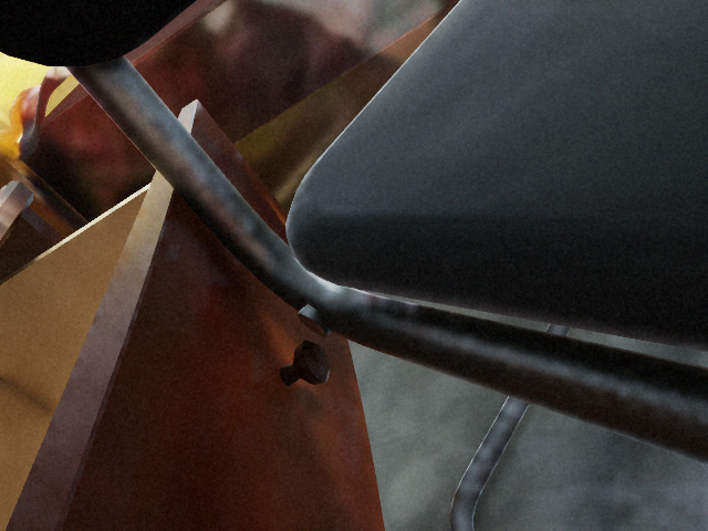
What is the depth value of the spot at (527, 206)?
0.133 m
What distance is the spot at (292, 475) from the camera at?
0.219 m
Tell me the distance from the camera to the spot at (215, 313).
0.228 m
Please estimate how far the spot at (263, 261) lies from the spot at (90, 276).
0.246 m
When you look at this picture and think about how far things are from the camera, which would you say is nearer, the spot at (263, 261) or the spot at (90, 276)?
the spot at (263, 261)
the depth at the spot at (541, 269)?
0.125 m
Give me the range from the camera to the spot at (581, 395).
0.146 m
